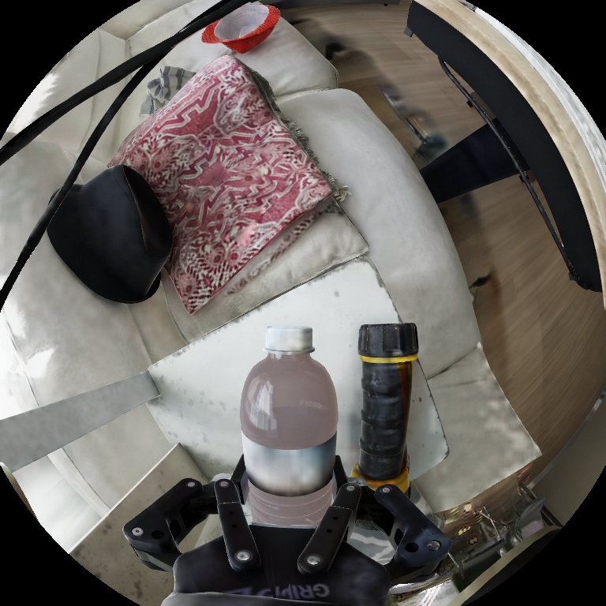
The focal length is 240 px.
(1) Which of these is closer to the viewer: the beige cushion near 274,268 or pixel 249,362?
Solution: pixel 249,362
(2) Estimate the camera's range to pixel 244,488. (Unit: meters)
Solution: 0.112
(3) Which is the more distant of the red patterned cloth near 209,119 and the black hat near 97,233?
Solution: red patterned cloth
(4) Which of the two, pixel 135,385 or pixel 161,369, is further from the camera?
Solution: pixel 161,369
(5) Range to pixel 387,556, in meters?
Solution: 0.249
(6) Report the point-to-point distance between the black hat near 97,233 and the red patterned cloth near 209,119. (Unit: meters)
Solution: 0.259
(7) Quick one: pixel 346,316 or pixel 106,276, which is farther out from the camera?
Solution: pixel 106,276
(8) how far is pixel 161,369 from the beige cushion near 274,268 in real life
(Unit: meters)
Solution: 0.242
